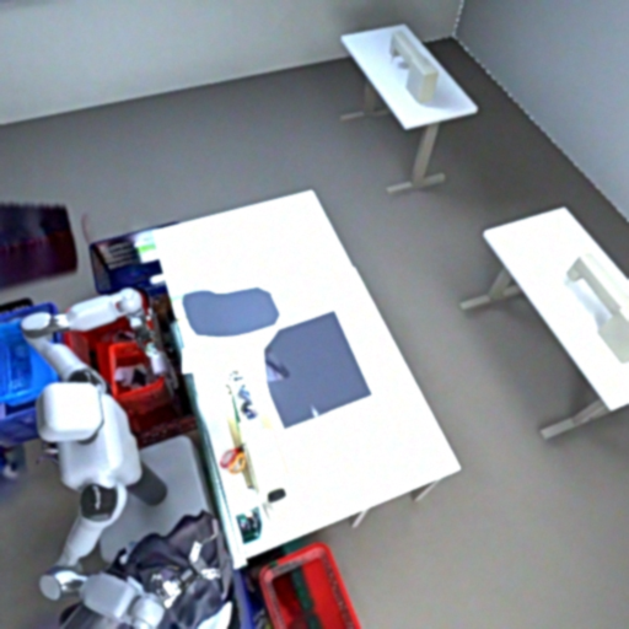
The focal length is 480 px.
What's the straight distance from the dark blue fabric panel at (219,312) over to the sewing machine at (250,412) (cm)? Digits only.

67

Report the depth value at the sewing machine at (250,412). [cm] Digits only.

190

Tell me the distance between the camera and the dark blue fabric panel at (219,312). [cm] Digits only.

239

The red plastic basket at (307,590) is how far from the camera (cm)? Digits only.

241

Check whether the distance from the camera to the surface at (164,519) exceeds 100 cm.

Yes.

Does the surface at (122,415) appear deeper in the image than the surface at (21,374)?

No.

